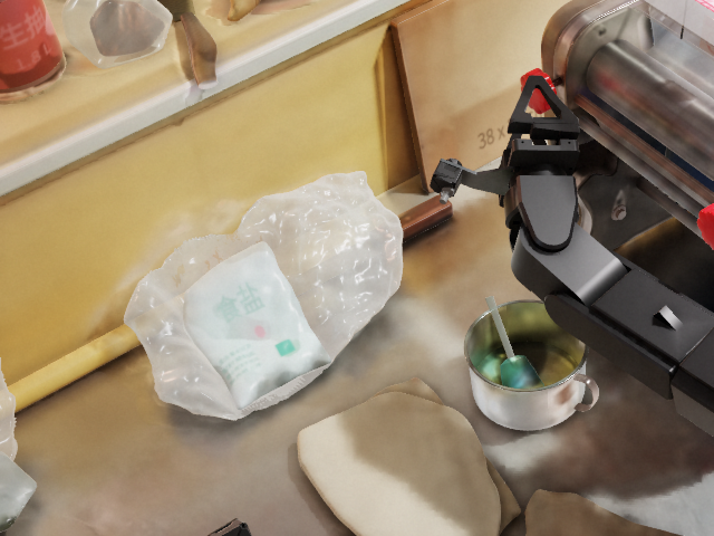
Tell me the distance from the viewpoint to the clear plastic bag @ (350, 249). Approx. 5.1 ft
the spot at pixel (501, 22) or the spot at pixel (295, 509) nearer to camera The spot at pixel (295, 509)
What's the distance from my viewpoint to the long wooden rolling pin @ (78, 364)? Approx. 5.1 ft
